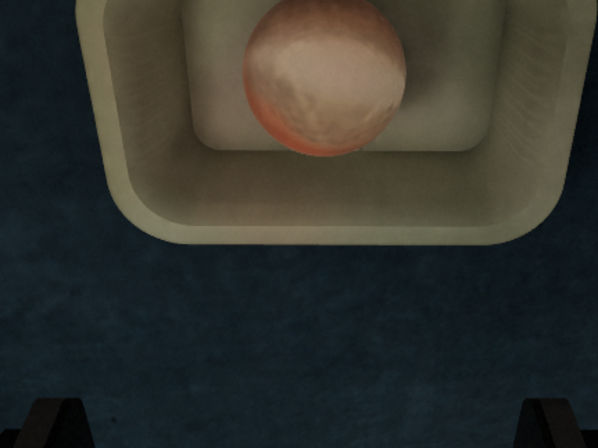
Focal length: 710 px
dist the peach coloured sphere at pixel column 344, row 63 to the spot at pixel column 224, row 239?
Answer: The distance is about 0.101 metres.
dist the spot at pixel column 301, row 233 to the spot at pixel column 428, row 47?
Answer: The distance is about 0.097 metres.
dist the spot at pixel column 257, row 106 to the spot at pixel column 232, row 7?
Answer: The distance is about 0.057 metres.
